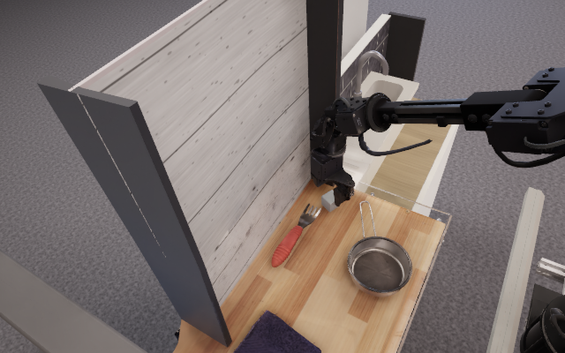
From this vantage point, how far off is the silver metal saucepan seen at column 380, row 259 in m?
Answer:
0.630m
The silver metal saucepan seen at column 380, row 259 from point column 522, row 63, distance in m?
Answer:
1.839m
Can you estimate how far point column 294, row 314 is from the fork seen at column 283, row 251 in m?
Answer:
0.101m
Point column 486, row 69 vs the fork seen at column 283, row 251: is the first one farther from the camera? True or false?
Answer:
true
Work out how far point column 3, row 258 is from the camera's viewpoint. Report lengths in m.
Answer:
0.399m
